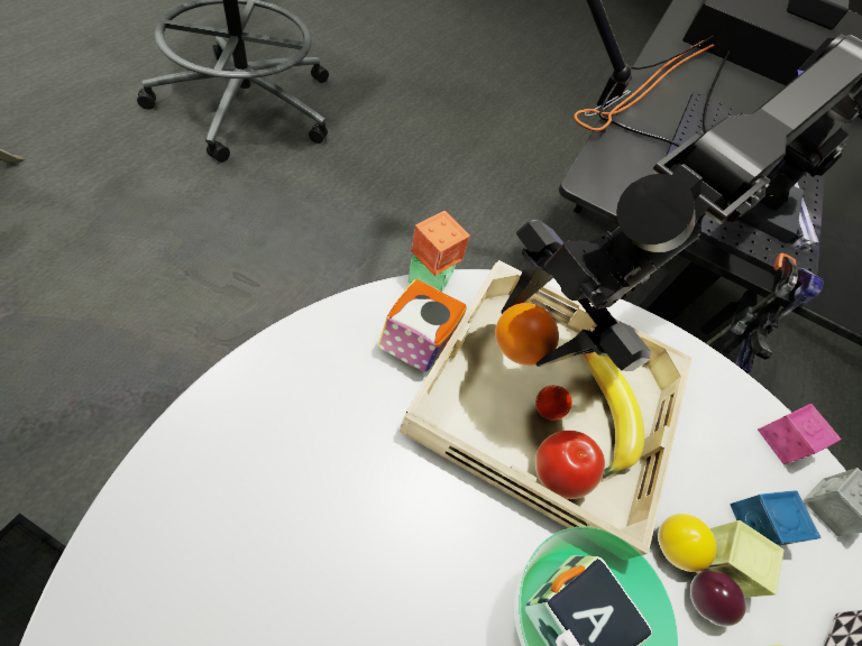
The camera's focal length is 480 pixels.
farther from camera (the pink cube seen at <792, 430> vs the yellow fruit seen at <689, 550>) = pink cube
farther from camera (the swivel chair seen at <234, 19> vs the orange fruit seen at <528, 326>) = swivel chair
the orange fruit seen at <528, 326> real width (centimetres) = 7
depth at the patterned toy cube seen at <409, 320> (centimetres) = 59
